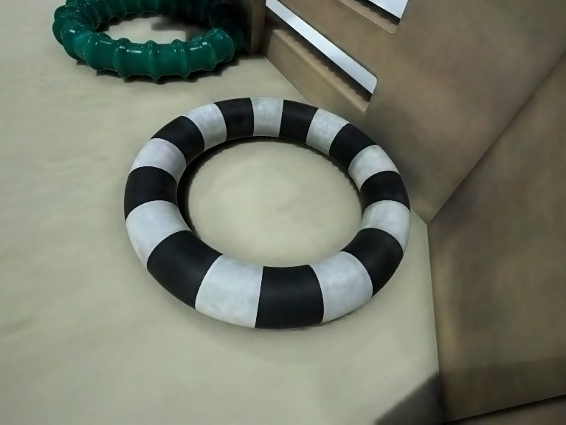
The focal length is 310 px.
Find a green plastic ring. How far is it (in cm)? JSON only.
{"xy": [221, 43], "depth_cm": 10.6}
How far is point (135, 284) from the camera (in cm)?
5.7
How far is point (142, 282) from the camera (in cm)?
5.8
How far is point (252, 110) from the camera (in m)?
0.081
